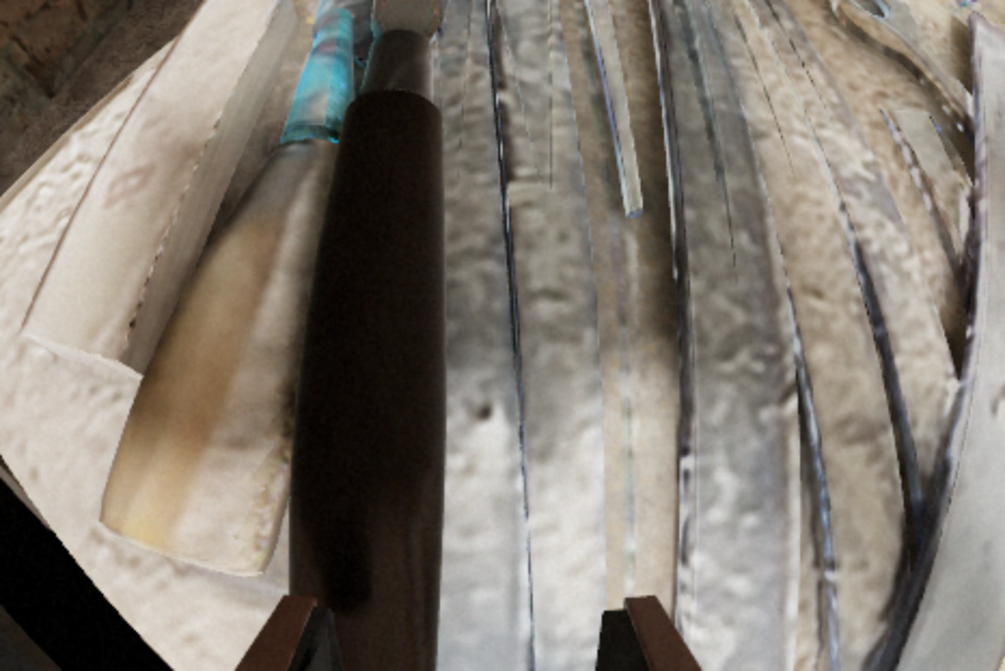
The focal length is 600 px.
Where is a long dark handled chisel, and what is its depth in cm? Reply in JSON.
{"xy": [378, 505], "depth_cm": 10.3}
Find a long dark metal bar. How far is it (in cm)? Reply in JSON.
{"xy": [727, 303], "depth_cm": 14.4}
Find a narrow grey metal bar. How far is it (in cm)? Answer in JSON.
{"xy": [527, 137], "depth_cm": 16.5}
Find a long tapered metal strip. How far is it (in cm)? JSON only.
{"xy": [906, 322], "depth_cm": 14.8}
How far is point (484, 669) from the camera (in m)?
0.118
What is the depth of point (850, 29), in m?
0.198
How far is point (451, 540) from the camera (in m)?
0.128
